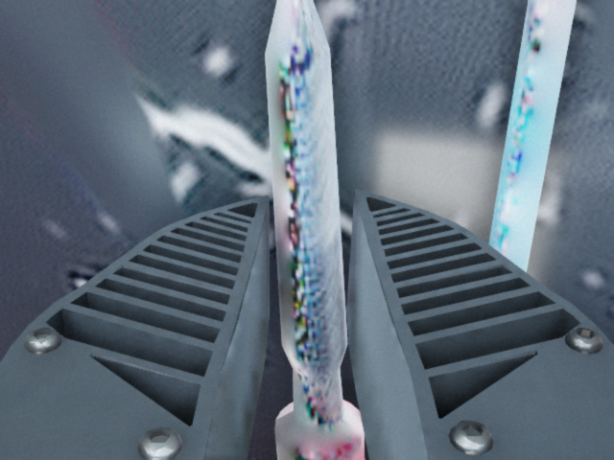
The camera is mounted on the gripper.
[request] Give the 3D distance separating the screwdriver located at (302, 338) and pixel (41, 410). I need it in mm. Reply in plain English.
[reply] The segment joining the screwdriver located at (302, 338) and pixel (41, 410) has a length of 51 millimeters.
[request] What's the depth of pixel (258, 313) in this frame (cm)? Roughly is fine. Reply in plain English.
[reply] The depth of pixel (258, 313) is 10 centimeters.
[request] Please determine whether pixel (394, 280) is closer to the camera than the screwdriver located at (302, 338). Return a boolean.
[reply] True
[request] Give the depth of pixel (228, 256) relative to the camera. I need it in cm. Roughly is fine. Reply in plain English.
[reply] The depth of pixel (228, 256) is 10 centimeters.
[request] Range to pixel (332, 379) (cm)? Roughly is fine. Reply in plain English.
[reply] Pixel (332, 379) sits 12 centimeters from the camera.
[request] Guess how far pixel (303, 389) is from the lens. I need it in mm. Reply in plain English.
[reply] Along the camera's viewing axis, pixel (303, 389) is 119 millimeters out.
